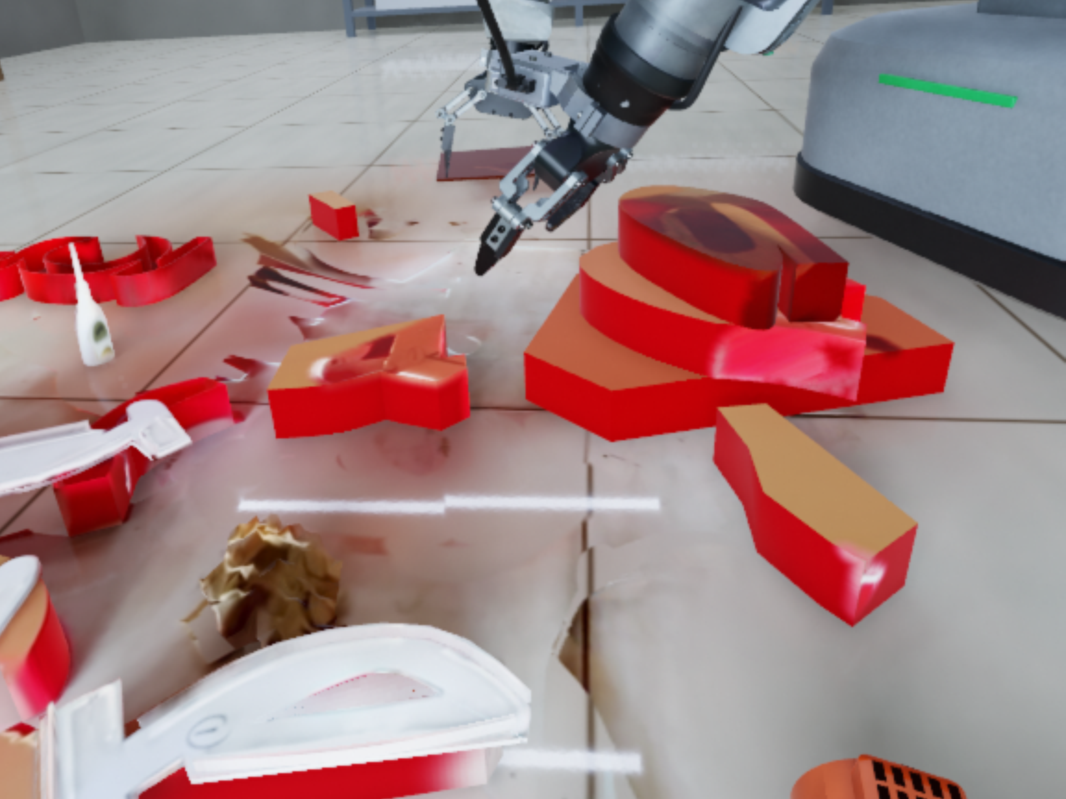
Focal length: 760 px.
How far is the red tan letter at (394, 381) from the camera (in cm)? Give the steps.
Real size ≈ 15.9 cm
Opposite edges: (270, 407), (465, 367)
Size in the image = sqrt((465 - 270)^2 + (407 - 367)^2) = 199 px
Distance = focal length * real size / size in the image = 760 * 15.9 / 199 = 60.7 cm
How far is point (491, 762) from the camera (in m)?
0.354
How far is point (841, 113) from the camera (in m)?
0.845
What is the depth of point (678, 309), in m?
0.588
